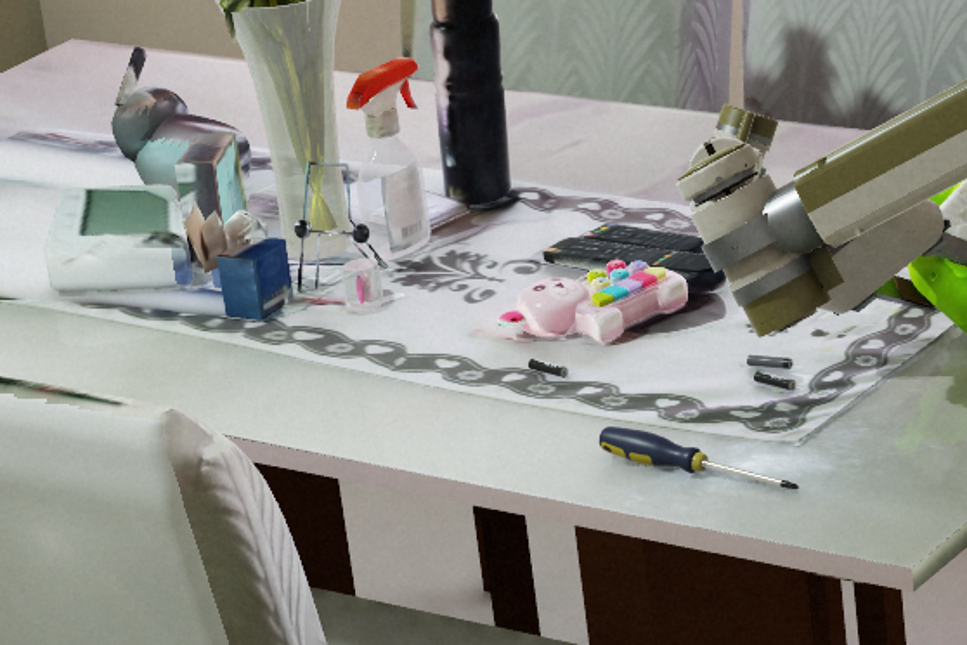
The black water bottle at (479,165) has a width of 0.07 m.
